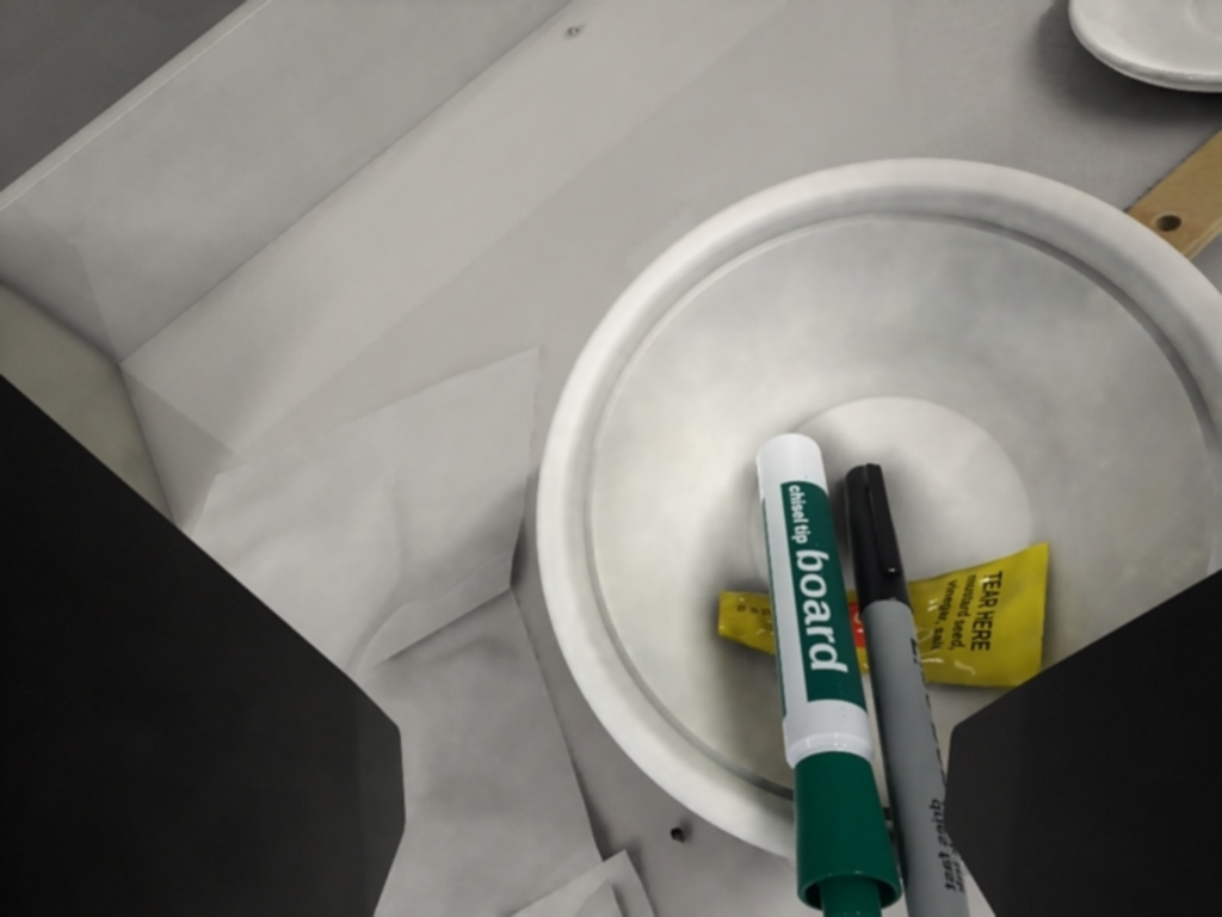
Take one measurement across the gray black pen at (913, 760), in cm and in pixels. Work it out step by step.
Actual size ≈ 1.1 cm
Edges: (883, 766), (940, 756)
Apparent size = √((940 − 883)² + (766 − 756)²) = 58 px
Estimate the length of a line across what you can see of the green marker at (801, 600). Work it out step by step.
Actual size ≈ 1.7 cm
Edges: (771, 604), (847, 596)
Apparent size = √((847 − 771)² + (604 − 596)²) = 76 px
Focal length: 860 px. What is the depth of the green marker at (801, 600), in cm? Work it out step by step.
Distance = focal length × actual size / apparent size = 860 × 1.7 / 76 = 19.2 cm
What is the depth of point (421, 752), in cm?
29.3
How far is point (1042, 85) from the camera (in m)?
0.354
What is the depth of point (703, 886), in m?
0.242
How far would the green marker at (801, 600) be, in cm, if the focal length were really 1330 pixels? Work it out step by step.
Distance = focal length × actual size / apparent size = 1330 × 1.7 / 76 = 29.8 cm
